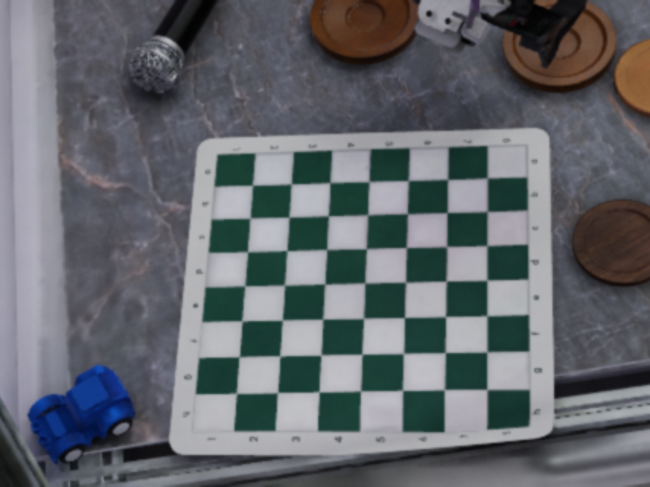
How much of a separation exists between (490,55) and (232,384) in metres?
0.426

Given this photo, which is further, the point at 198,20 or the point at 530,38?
the point at 198,20

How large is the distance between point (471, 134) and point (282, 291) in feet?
0.789

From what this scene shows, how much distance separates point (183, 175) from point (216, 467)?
1.005 ft

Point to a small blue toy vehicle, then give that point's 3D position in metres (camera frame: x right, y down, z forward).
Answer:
(67, 414), at (-0.227, 0.151, 1.729)

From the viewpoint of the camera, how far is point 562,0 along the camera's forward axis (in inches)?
69.74

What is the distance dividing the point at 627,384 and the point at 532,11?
1.134ft

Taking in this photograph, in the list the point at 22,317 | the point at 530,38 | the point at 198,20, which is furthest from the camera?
the point at 198,20

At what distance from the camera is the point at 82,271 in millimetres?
1833

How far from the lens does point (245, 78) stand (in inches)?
76.02

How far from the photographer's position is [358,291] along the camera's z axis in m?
1.784

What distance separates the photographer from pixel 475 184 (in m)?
1.830

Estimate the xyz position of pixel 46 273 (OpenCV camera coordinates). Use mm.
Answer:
(-262, 28, 1841)

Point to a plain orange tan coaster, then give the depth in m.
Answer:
(643, 69), 1.870 m

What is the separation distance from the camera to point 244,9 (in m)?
1.978

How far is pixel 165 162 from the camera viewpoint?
6.197 ft

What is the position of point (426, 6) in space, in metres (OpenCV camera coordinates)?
(0.088, -0.204, 1.690)

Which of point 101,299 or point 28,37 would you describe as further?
point 28,37

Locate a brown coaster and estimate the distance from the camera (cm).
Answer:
[638, 239], 177.1 cm

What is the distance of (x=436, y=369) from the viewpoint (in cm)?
173.1
